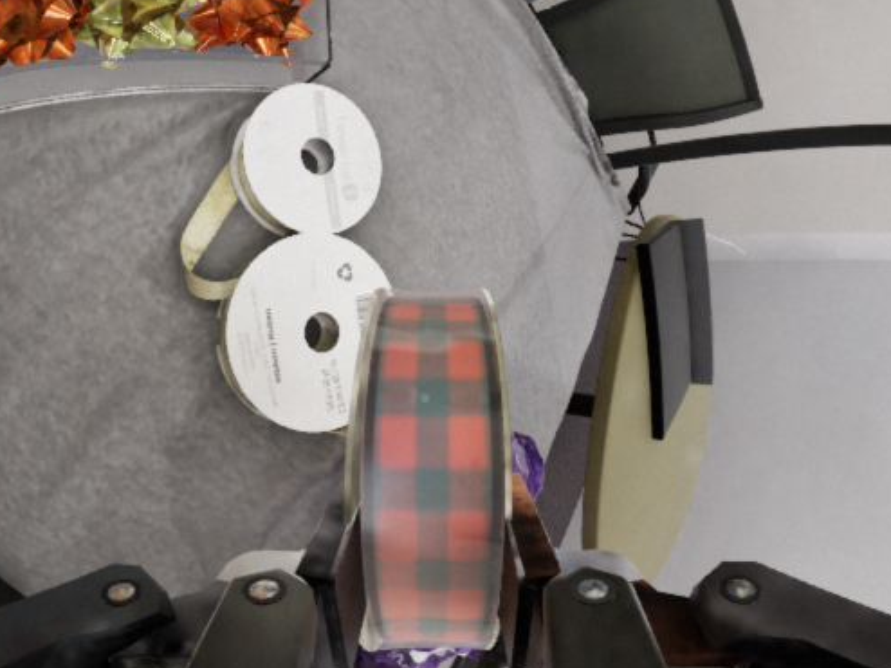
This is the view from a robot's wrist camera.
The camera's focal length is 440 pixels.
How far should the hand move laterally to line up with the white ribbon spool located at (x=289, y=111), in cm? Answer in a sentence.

Measured left/right from the fingertips, the white ribbon spool located at (x=289, y=111) sits 7.3 cm to the left.

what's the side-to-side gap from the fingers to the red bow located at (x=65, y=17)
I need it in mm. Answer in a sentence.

The left/right gap between the gripper fingers and the red bow located at (x=65, y=17) measures 149 mm to the left.

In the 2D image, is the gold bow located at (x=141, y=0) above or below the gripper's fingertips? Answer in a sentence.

In the 2D image, the gold bow located at (x=141, y=0) is above the gripper's fingertips.

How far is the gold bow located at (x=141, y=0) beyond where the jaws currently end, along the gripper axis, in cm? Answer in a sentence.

Looking down the gripper's axis, the fingertips are behind the gold bow located at (x=141, y=0) by 4.9 cm.

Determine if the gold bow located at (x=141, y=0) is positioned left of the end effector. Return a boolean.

true

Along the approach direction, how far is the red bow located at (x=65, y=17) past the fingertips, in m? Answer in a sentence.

The axial distance from the jaws to the red bow located at (x=65, y=17) is 0.023 m.

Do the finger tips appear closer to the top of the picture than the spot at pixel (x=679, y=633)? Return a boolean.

True.

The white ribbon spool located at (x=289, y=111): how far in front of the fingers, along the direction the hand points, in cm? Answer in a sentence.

Only counting the approach direction, the white ribbon spool located at (x=289, y=111) is forward of the fingertip plane by 11.5 cm.

